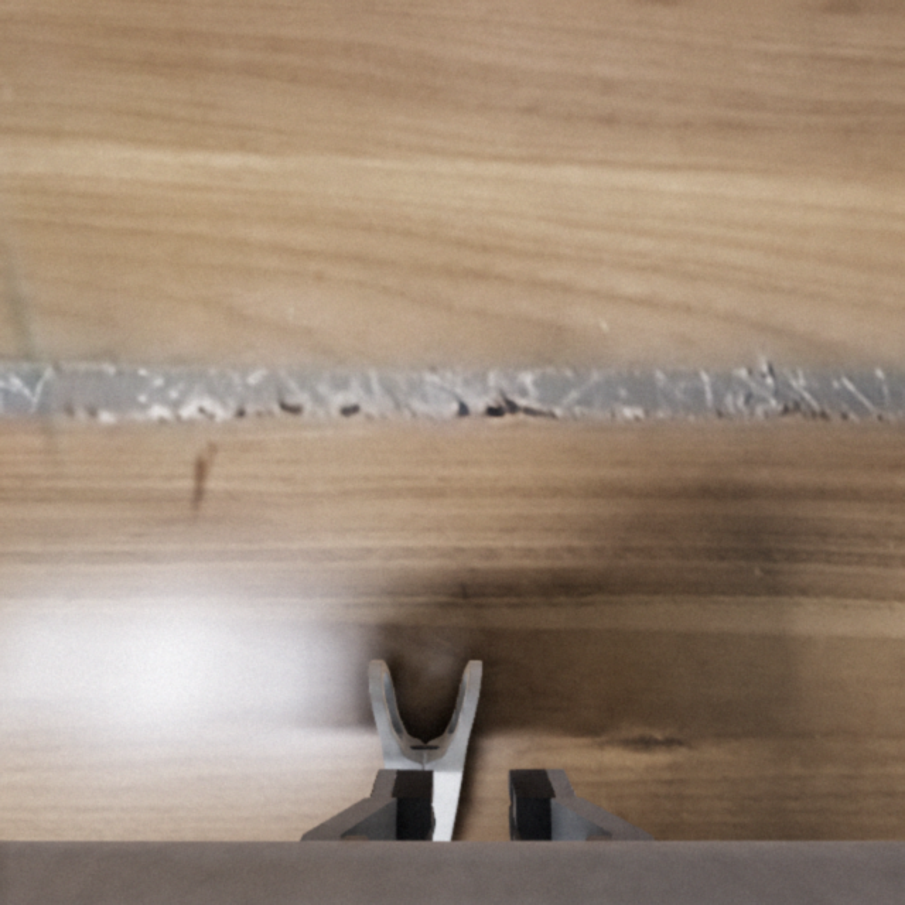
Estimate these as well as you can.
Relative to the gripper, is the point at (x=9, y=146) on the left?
Yes.
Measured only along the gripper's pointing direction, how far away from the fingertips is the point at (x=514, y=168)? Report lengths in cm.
3.7 cm along the approach axis.
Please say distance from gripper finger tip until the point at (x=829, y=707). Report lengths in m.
About 0.130 m from the point at (x=829, y=707).
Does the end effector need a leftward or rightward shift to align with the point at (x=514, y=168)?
My answer: right.
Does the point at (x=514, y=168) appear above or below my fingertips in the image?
In the image, the point at (x=514, y=168) is above the fingertips.
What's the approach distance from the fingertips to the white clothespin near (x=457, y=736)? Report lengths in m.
The white clothespin near (x=457, y=736): 0.017 m.
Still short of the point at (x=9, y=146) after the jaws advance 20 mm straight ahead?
Yes.
